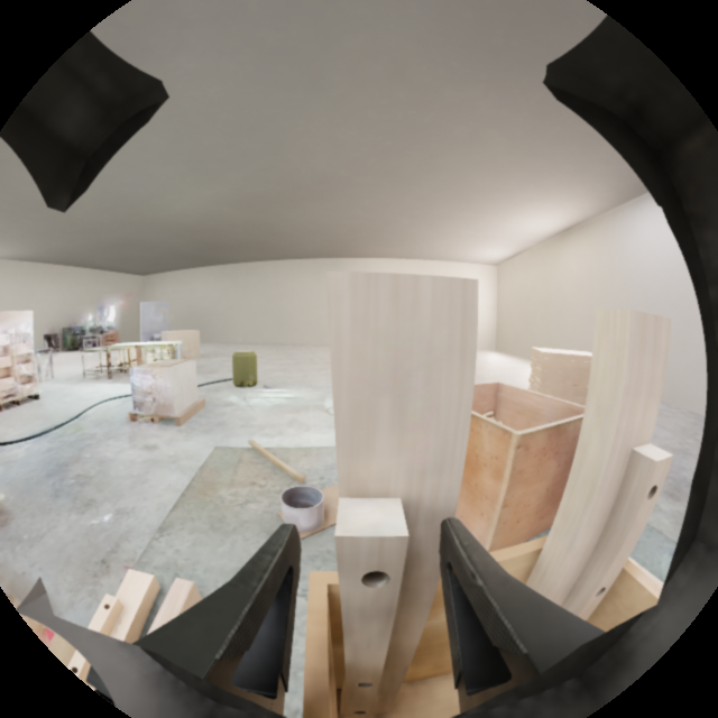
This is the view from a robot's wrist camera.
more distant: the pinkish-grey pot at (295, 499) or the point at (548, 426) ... the pinkish-grey pot at (295, 499)
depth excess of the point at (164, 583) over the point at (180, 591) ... 1.5 inches
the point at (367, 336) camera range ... 3.4 inches
